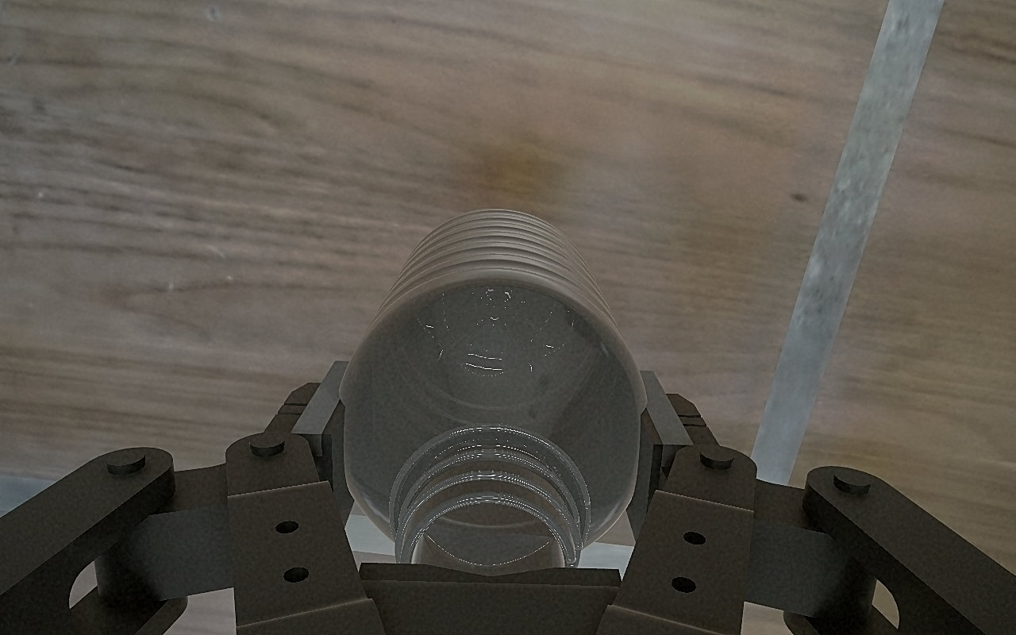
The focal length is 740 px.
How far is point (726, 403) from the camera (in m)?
0.290
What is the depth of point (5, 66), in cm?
24.8
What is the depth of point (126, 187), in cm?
26.1
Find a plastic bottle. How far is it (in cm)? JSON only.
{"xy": [441, 461], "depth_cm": 10.3}
